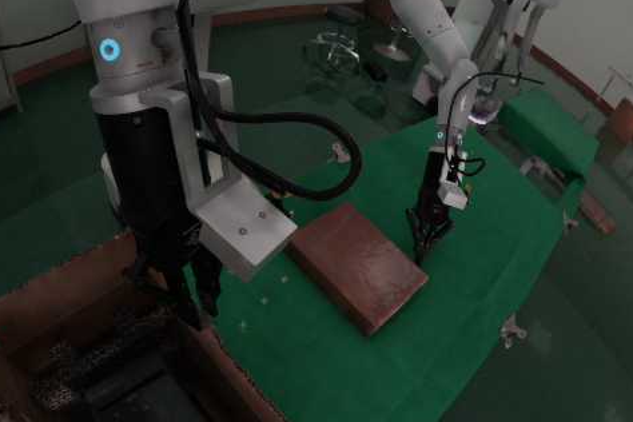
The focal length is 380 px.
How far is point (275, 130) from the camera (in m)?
2.171
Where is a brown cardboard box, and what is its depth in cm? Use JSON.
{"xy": [345, 257], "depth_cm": 71.5}
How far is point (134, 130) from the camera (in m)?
0.207
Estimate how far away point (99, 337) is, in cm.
66.2
